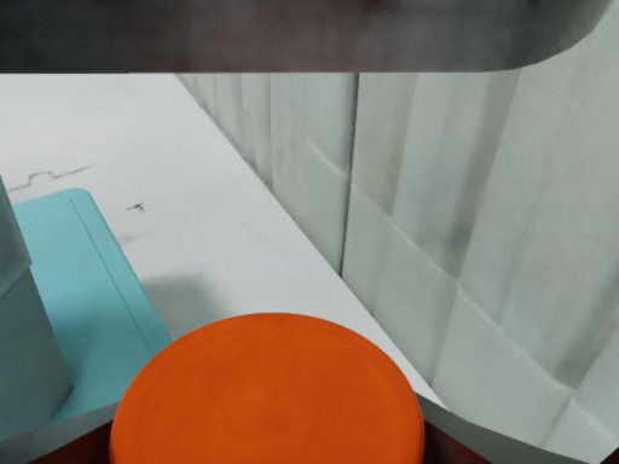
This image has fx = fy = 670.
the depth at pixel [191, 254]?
53.1 centimeters
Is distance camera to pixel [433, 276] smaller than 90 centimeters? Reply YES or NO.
YES
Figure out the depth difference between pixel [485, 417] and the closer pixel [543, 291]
7.8 centimeters
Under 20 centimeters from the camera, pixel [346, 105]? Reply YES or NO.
NO
